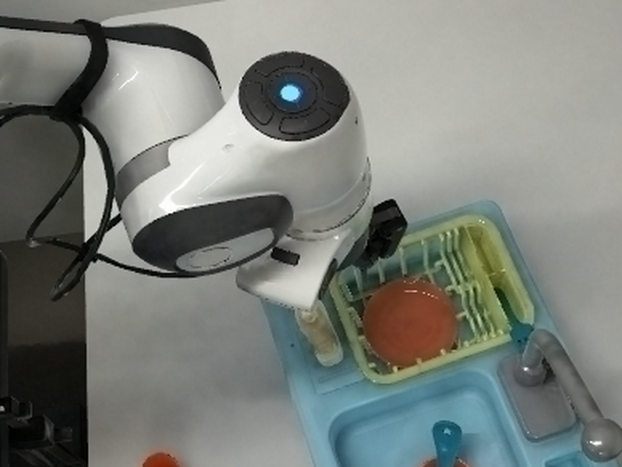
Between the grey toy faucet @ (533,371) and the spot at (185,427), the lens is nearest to the grey toy faucet @ (533,371).
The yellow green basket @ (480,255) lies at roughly 1.2 metres from the camera.
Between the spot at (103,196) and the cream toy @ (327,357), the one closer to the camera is the cream toy @ (327,357).
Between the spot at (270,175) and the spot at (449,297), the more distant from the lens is the spot at (449,297).
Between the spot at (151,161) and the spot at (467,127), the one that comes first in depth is the spot at (151,161).
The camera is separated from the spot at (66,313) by 2.0 metres.
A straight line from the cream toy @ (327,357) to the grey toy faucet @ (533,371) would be 0.2 metres long.
